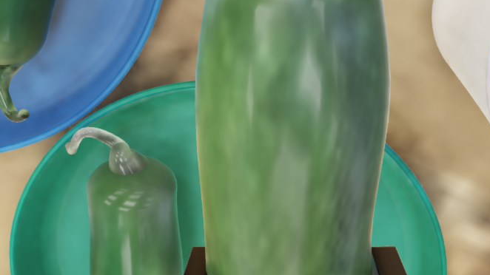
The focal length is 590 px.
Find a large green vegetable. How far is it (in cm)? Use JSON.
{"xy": [264, 202], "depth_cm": 11.6}
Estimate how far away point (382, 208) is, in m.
0.258
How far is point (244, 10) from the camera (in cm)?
10.7
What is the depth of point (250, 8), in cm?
10.6
